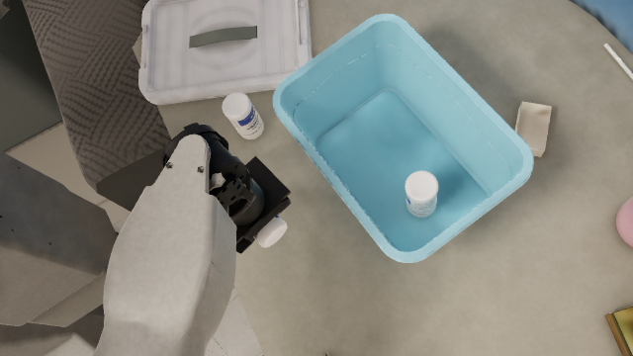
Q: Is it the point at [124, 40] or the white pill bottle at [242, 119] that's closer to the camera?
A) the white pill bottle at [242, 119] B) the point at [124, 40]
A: A
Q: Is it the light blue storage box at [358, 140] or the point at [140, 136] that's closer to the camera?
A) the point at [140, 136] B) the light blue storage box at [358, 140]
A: B
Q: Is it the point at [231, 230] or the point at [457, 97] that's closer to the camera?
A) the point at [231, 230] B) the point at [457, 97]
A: A
